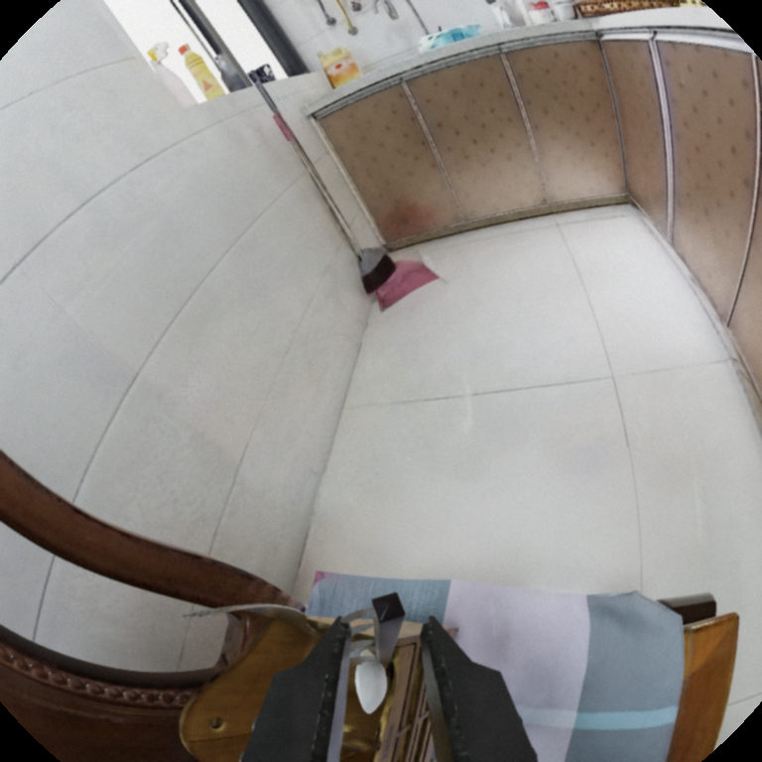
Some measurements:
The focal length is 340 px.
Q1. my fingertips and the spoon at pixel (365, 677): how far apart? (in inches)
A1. 2.7 inches.

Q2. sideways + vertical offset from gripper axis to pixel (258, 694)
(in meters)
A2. 0.068 meters left and 0.098 meters down.

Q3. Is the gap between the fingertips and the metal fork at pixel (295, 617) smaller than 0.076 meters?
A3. No.

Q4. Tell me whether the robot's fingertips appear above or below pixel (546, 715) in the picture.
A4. Above.

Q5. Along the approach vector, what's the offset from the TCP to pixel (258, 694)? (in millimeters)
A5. 39 millimeters.

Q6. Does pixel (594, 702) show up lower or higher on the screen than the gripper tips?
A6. Lower.

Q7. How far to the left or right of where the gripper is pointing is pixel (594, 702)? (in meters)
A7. 0.156 meters right.

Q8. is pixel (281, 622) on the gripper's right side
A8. No.

